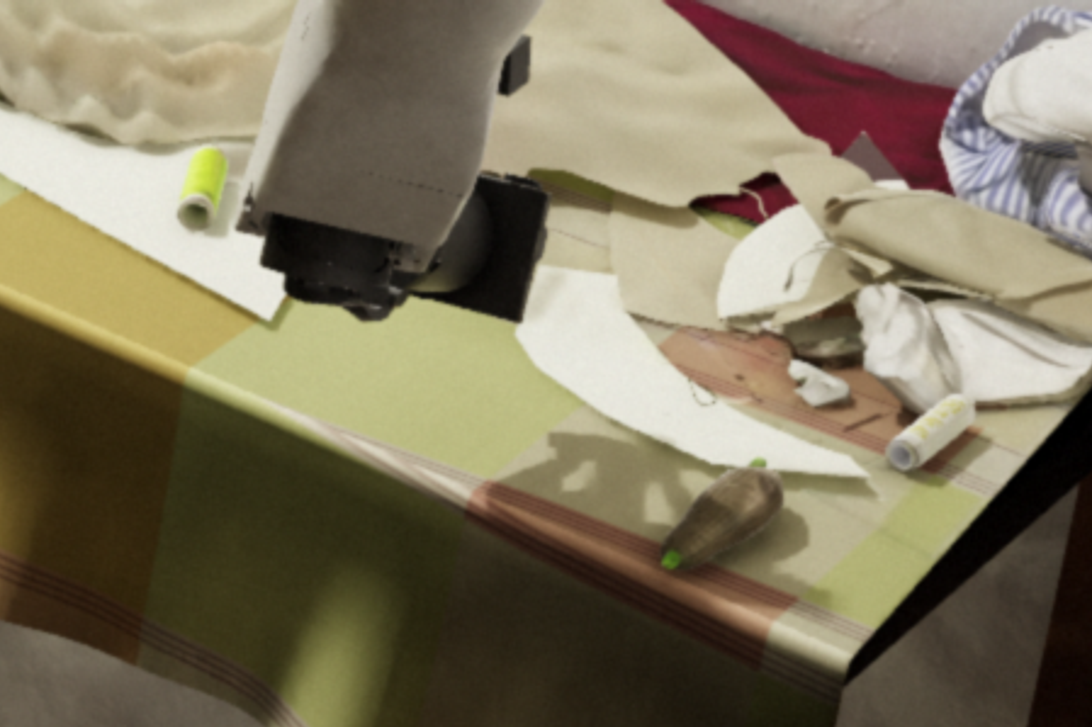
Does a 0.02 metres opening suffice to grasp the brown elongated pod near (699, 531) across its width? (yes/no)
No.
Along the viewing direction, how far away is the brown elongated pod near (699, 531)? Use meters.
2.37 metres.
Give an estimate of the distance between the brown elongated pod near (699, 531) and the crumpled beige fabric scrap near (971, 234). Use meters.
0.35 metres.
